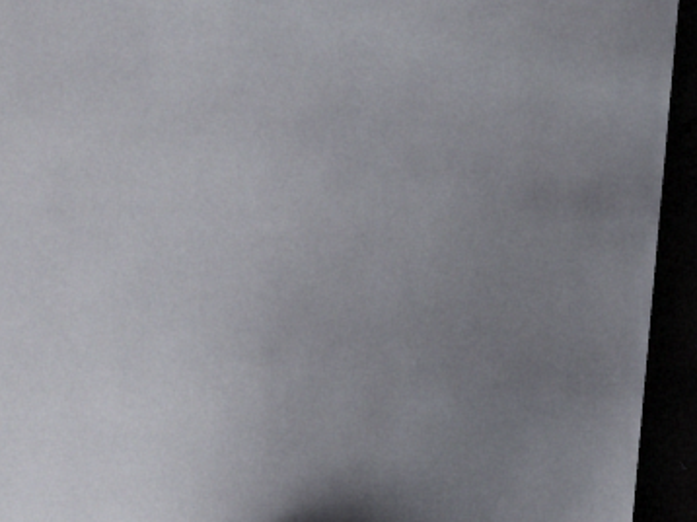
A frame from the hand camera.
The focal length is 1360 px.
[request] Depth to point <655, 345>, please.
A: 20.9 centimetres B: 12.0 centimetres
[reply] B
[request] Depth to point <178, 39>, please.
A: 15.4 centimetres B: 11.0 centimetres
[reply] B
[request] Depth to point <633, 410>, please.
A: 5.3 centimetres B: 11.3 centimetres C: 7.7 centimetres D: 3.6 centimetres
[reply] B
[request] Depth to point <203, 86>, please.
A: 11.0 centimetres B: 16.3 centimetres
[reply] A
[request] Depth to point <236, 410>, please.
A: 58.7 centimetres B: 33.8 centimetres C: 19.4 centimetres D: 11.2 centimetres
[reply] D
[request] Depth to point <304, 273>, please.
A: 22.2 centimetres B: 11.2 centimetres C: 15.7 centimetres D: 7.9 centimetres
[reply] B
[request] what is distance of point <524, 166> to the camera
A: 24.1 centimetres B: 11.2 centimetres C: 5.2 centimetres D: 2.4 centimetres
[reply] B
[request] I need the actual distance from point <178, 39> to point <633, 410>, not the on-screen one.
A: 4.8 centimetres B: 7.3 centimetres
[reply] A
